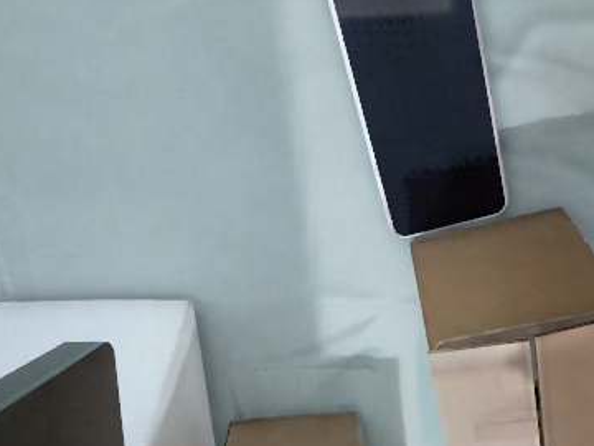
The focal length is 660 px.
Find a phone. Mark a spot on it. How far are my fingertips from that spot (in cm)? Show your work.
Where the fingertips would meet: at (396, 382), depth ≈ 11.5 cm
Phone: at (436, 109), depth ≈ 39.7 cm
Ahead = object depth - fingertip depth = 39.7 - 11.5 = 28.2 cm
Right of the fingertips ≈ 2.8 cm
Down from the fingertips ≈ -13.3 cm
Distance = √(ahead² + right² + down²) = √(28.2² + 2.8² + (-13.3)²) = 31.3 cm
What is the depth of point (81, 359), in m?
0.089
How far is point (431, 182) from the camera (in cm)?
42.1
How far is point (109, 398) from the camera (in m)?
0.098
